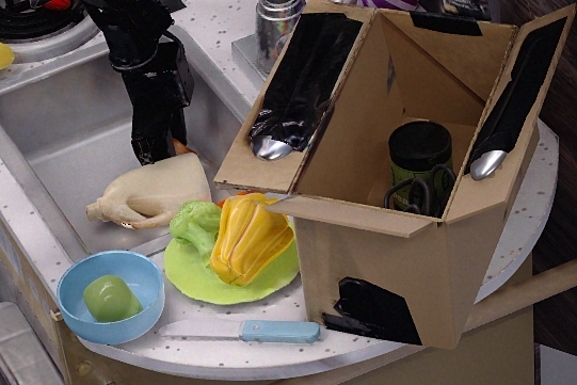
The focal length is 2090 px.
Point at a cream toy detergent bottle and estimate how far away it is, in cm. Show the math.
Pixel: (139, 199)
Edges: (87, 216), (206, 179)
Span in the image = sqrt((206 - 87)^2 + (216 - 179)^2) = 125 px
Actual span: about 9.7 cm
Distance = focal length * actual span / span in the image = 2090 * 9.7 / 125 = 162.2 cm
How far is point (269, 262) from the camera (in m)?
1.50
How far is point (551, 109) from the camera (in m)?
1.56
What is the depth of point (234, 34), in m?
1.71
